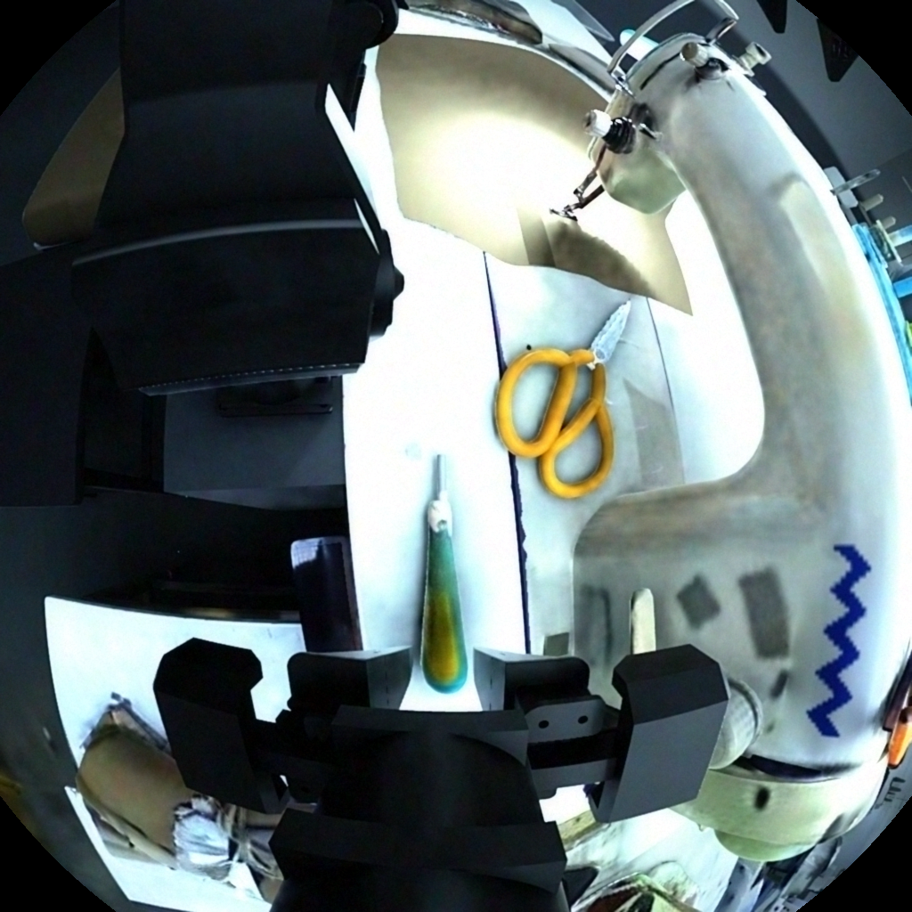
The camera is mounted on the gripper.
[request] Hey, is the hand aimed at the surface at x=449, y=589 to within about 0.05 meters?
[reply] Yes
[request] Along the approach axis, how far is the surface at x=573, y=465 ahead of the jaws?
[reply] About 0.079 meters
[request] Which of the orange handled scissors at x=562, y=398 or the surface at x=341, y=646 is nearest the gripper's fingertips?
[reply] The surface at x=341, y=646
[request] Work out how far left or right the surface at x=573, y=465 is from the claw.
[reply] Right 0.088 meters
